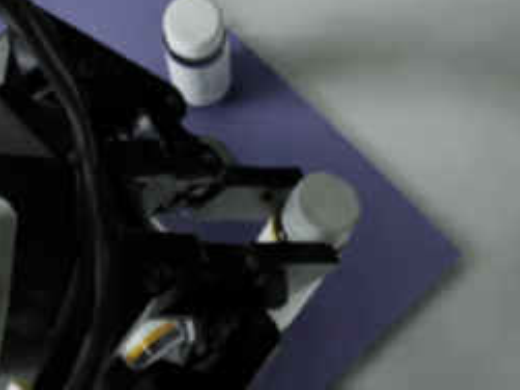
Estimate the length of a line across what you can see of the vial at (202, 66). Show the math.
Physical size: about 2.3 cm
Opposite edges: (169, 69), (229, 65)
Size in the image = sqrt((229 - 169)^2 + (69 - 65)^2) = 60 px
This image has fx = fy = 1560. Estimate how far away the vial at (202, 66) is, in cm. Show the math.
Depth = focal length * physical size / size in the image = 1560 * 2.3 / 60 = 59.8 cm
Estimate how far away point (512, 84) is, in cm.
62.3
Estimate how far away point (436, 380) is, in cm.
58.9
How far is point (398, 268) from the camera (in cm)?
60.2
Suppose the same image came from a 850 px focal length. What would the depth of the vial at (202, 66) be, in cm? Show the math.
Depth = focal length * physical size / size in the image = 850 * 2.3 / 60 = 32.6 cm
